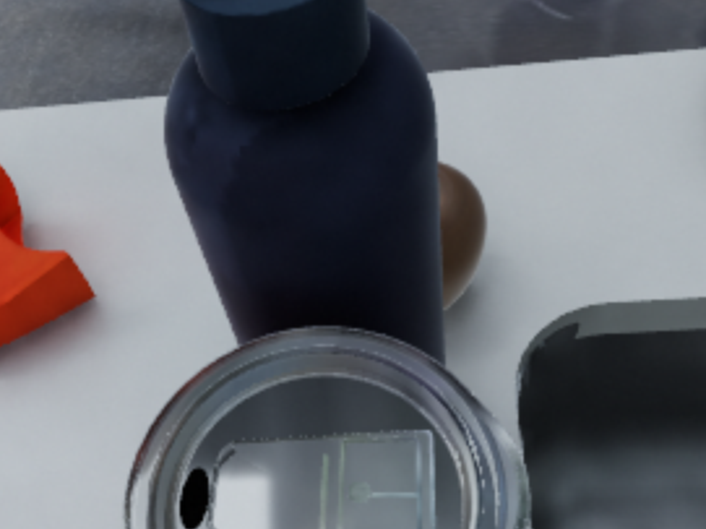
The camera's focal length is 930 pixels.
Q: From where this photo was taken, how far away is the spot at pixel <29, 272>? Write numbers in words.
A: Forty centimetres
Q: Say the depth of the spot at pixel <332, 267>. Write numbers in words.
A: Twenty-four centimetres
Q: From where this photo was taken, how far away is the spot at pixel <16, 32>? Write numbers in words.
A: One hundred ninety-eight centimetres
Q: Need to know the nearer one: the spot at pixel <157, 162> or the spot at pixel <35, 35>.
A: The spot at pixel <157, 162>
